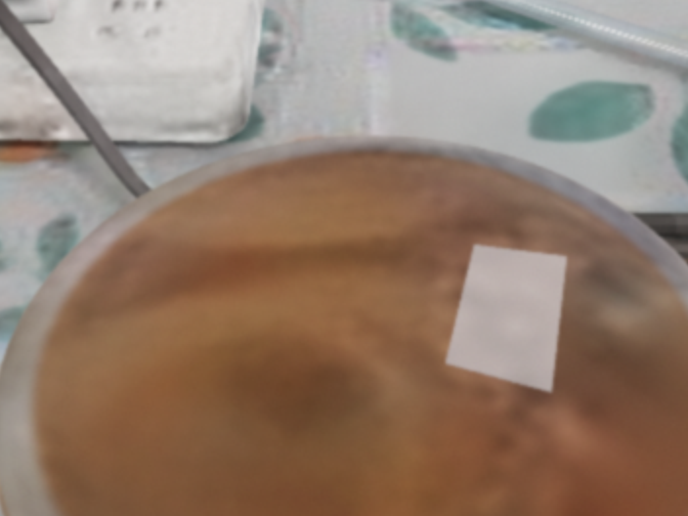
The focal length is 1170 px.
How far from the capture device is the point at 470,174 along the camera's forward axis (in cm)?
15.2

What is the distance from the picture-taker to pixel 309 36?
38.3 cm

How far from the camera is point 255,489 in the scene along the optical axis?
117 mm

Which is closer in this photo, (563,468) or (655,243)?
(563,468)

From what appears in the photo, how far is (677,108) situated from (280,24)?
0.431 ft

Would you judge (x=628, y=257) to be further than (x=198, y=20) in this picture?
No

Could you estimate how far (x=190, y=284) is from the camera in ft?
0.452

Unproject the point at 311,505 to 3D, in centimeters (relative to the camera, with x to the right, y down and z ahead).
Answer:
(-0.3, 2.4, 11.6)

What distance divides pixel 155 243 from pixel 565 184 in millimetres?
53

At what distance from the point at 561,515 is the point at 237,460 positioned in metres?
0.033

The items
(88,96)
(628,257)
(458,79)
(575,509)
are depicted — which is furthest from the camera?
(458,79)

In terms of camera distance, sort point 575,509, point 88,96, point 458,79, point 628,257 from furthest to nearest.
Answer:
point 458,79 → point 88,96 → point 628,257 → point 575,509

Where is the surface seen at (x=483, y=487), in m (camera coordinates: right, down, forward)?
(0.014, 0.023, 0.117)

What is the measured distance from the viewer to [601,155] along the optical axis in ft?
1.107

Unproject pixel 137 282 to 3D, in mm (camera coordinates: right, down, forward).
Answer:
(-24, 3, 138)

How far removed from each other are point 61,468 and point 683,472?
62mm

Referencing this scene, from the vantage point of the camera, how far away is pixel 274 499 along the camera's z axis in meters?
0.116

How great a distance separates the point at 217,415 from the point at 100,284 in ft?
0.081

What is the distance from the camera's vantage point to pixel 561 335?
13.2cm

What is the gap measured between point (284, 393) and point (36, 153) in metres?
0.239

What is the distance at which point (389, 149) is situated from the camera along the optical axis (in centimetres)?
15.6

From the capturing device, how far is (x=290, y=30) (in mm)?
385
